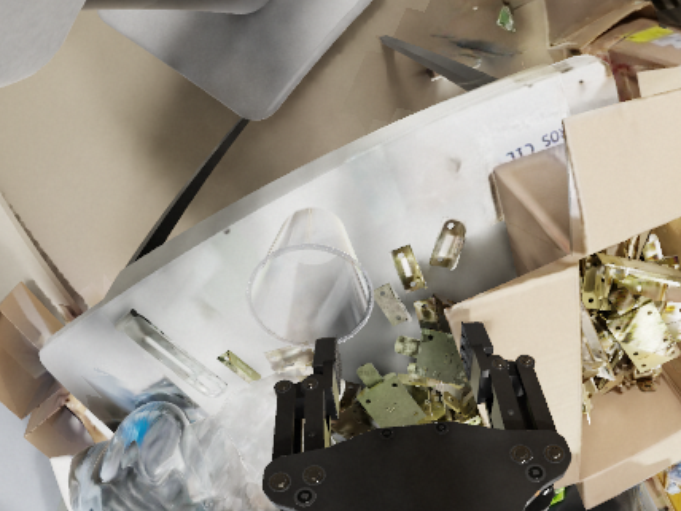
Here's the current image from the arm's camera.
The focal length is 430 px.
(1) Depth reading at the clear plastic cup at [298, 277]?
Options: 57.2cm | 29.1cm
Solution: 29.1cm
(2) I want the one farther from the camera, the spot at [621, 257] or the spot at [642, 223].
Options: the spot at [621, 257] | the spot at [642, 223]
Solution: the spot at [621, 257]
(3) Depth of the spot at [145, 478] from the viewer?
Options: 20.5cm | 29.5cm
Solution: 29.5cm
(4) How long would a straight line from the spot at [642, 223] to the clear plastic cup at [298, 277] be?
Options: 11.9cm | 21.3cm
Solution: 21.3cm
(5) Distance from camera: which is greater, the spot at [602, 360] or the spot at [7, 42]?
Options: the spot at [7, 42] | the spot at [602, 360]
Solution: the spot at [602, 360]
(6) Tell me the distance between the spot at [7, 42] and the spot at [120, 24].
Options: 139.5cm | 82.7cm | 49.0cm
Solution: 82.7cm
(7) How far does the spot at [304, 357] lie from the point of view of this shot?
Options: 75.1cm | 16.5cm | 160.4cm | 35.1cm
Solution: 35.1cm
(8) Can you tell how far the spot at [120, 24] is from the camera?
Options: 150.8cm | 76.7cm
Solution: 76.7cm
